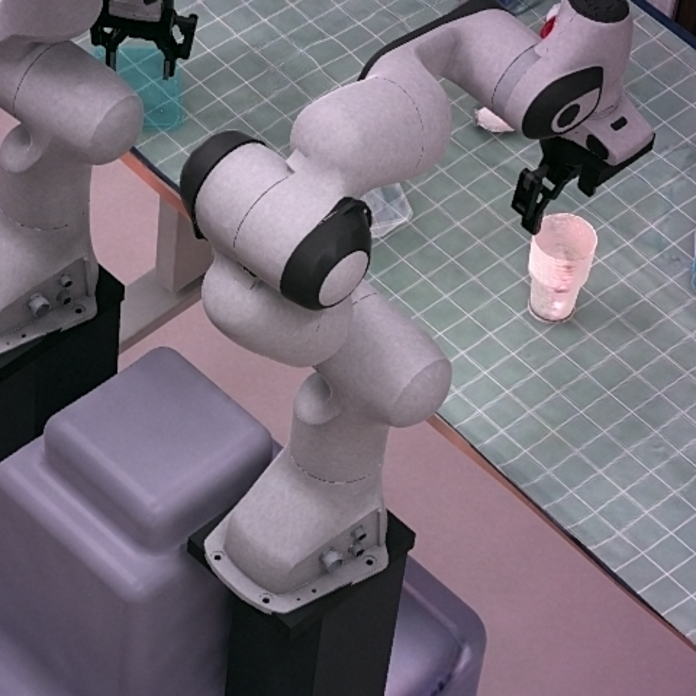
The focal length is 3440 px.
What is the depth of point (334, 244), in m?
3.376
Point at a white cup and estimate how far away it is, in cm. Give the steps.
Pixel: (560, 241)
Edge pixels: (542, 321), (571, 214)
Apparent span = sqrt((571 - 542)**2 + (321 - 214)**2) = 111 px
Physical span ~ 14.3 cm
Depth = focal length * physical span / apparent span = 3440 * 14.3 / 111 = 443.2 cm
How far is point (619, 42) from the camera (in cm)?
367.8
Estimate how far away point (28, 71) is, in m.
3.903
